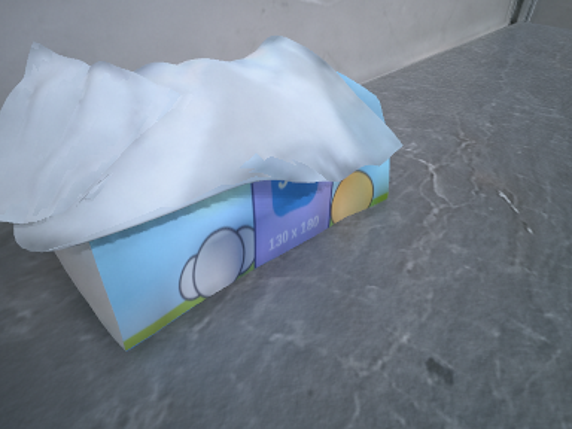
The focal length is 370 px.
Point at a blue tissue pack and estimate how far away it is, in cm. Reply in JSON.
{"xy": [172, 148], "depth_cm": 10.4}
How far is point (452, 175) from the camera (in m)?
0.211
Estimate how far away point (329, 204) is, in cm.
16.4
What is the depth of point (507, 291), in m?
0.145
